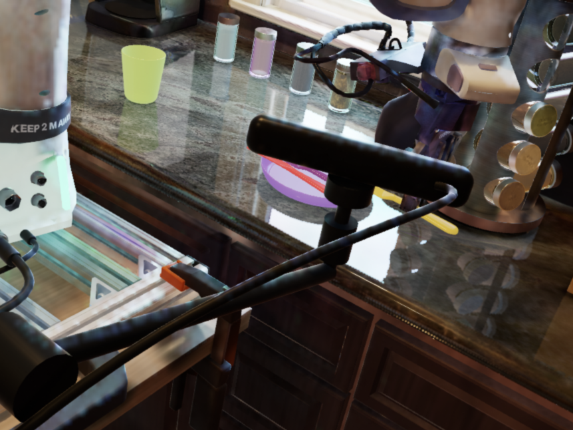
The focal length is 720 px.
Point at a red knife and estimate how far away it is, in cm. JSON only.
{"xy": [312, 183], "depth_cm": 106.8}
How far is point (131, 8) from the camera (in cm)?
162.6
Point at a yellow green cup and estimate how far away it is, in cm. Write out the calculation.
Location: (145, 70)
Edge pixels: (143, 45), (143, 103)
Apparent span = 103 - 45 = 58 px
Actual span ≈ 10.5 cm
Depth = focal length * actual span / apparent span = 720 * 10.5 / 58 = 130.3 cm
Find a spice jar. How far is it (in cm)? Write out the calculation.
Location: (542, 124)
Edge pixels: (515, 109), (554, 125)
Apparent span = sqrt((554 - 515)^2 + (125 - 109)^2) = 42 px
Actual span ≈ 5.5 cm
Depth = focal length * actual span / apparent span = 720 * 5.5 / 42 = 94.3 cm
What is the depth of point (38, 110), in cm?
81.1
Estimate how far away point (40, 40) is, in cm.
76.3
